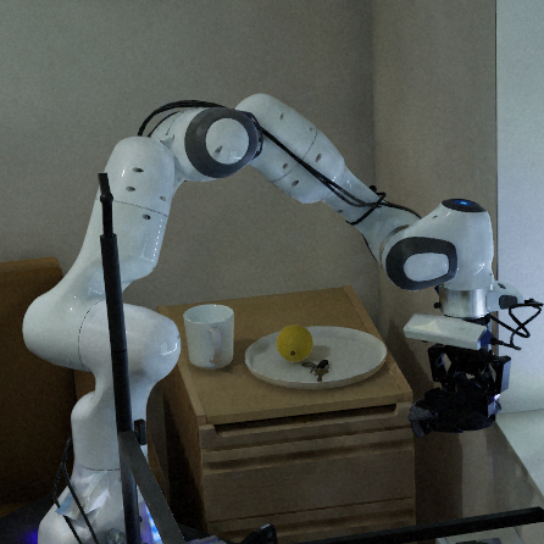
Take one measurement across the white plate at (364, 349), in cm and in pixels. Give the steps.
Real span ≈ 26.2 cm
Edge pixels: (243, 357), (385, 357)
Span in the image = 385 - 243 = 142 px
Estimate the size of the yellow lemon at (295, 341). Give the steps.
Real span ≈ 6.6 cm
Edge pixels: (281, 356), (307, 330)
Span in the image = sqrt((307 - 281)^2 + (356 - 330)^2) = 37 px
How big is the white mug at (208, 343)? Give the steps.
Real span ≈ 12.8 cm
Edge pixels: (208, 304), (208, 369)
Span in the image = 369 - 304 = 65 px
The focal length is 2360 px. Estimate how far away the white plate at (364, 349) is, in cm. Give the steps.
Depth = focal length * real span / span in the image = 2360 * 26.2 / 142 = 435.4 cm
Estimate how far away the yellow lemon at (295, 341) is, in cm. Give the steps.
Depth = focal length * real span / span in the image = 2360 * 6.6 / 37 = 421.0 cm
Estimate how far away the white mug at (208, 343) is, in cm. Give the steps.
Depth = focal length * real span / span in the image = 2360 * 12.8 / 65 = 464.7 cm
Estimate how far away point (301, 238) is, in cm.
487.7
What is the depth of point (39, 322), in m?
3.454
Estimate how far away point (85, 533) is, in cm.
346.6
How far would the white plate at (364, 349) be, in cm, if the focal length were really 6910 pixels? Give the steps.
Depth = focal length * real span / span in the image = 6910 * 26.2 / 142 = 1274.9 cm
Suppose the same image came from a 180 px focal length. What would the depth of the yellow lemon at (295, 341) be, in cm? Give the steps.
Depth = focal length * real span / span in the image = 180 * 6.6 / 37 = 32.1 cm
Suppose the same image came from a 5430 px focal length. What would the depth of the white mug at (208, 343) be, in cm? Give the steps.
Depth = focal length * real span / span in the image = 5430 * 12.8 / 65 = 1069.3 cm
